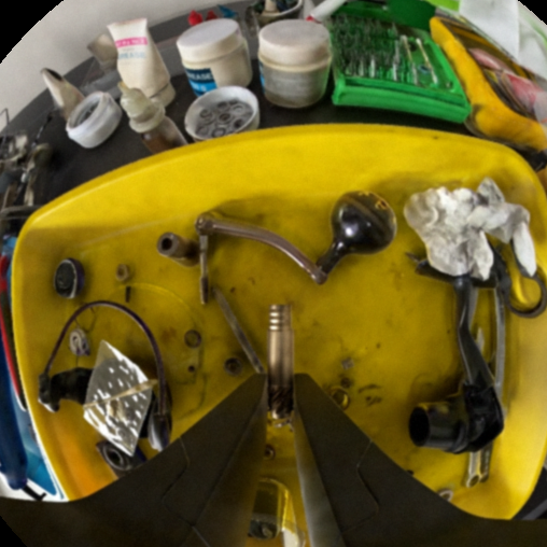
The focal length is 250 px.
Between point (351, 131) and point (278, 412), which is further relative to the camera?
point (351, 131)

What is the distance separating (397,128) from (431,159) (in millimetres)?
29

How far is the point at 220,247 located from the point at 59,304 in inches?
5.57

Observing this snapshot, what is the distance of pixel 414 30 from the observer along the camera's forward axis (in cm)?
14.0

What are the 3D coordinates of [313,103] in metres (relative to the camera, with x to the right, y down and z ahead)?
(0.027, -0.123, 0.153)

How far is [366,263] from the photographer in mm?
136

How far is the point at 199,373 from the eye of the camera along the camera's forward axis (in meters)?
0.137

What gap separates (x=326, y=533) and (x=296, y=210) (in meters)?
0.142

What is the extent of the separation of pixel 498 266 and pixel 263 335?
0.153 meters

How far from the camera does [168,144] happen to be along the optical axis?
5.13 inches

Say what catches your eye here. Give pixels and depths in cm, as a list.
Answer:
- metal cylindrical shaft (276, 383): 6.4 cm
- crumpled white tissue (460, 242): 10.8 cm
- green screwdriver bit case (356, 36): 13.3 cm
- reel handle (372, 224): 10.4 cm

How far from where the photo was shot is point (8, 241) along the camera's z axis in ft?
0.444

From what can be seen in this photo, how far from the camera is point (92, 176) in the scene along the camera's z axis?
0.543ft

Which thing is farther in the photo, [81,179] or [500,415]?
[81,179]

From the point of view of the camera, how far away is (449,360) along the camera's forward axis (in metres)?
0.124

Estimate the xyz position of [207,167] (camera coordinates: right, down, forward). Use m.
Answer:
(-0.033, -0.052, 0.115)

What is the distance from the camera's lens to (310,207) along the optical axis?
0.466 ft

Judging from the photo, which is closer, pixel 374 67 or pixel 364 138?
pixel 364 138
